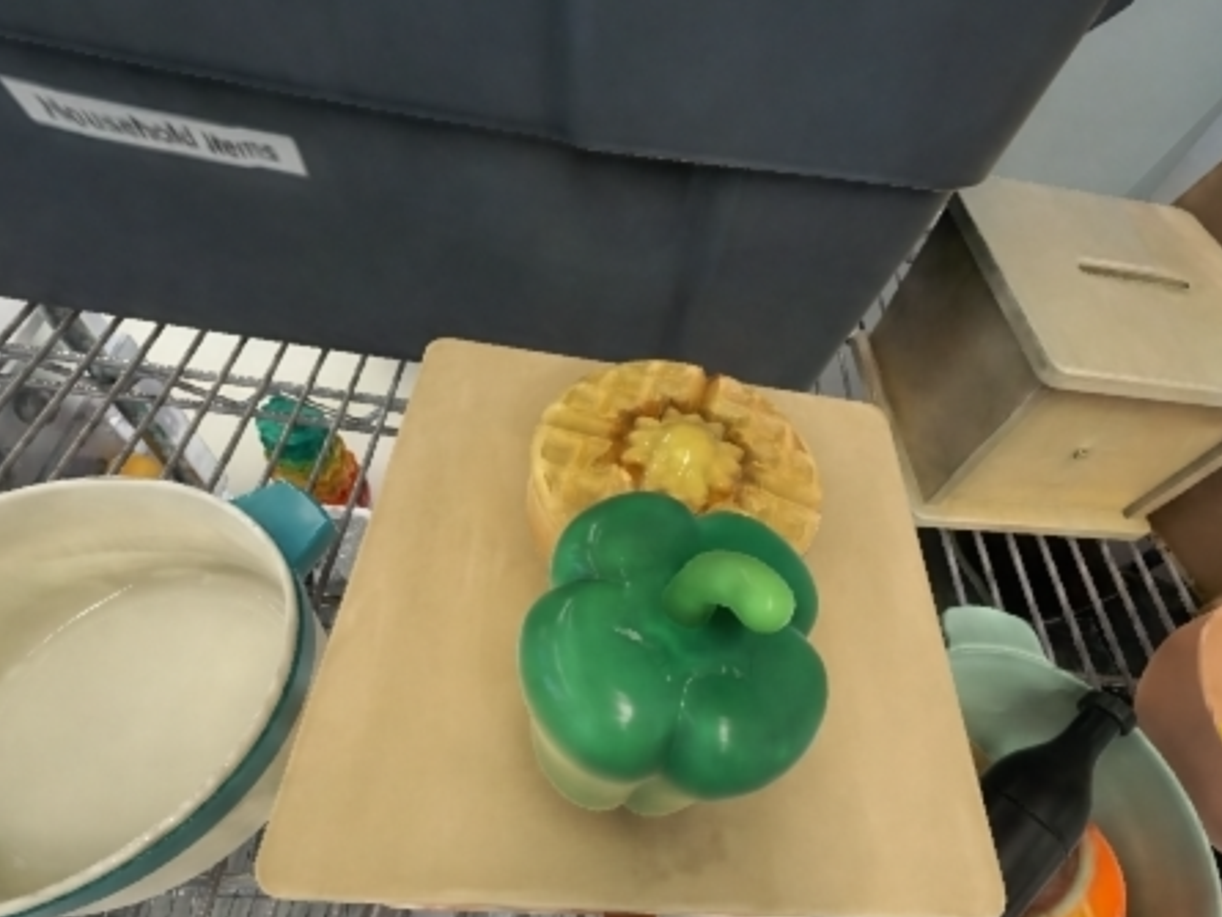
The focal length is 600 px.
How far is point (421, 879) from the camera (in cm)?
11.1
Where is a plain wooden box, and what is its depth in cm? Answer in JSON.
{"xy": [1066, 426], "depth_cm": 27.9}
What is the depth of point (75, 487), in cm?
19.2
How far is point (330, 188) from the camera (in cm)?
21.5
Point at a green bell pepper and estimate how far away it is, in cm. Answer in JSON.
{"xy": [652, 679], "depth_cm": 7.8}
